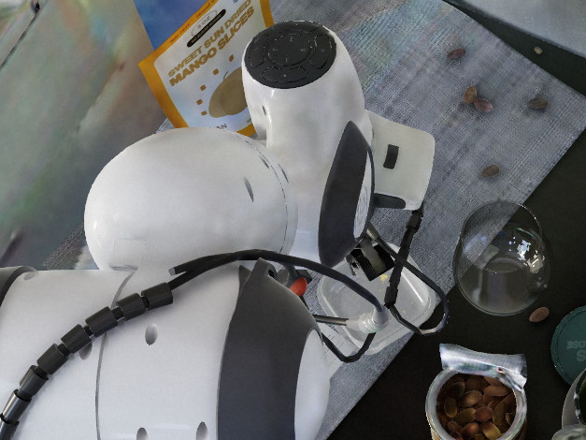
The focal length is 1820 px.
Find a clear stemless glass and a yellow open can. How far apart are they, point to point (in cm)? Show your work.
Clear stemless glass: at (514, 263), depth ≈ 164.8 cm
Yellow open can: at (459, 363), depth ≈ 155.5 cm
Offset across the image ≈ 10.4 cm
Depth offset = 164.8 - 155.5 = 9.3 cm
Straight-line distance = √(offset across the image² + depth offset²) = √(10.4² + 9.3²) = 14.0 cm
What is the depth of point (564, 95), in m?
1.709
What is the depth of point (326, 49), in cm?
133.2
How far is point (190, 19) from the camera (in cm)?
157.8
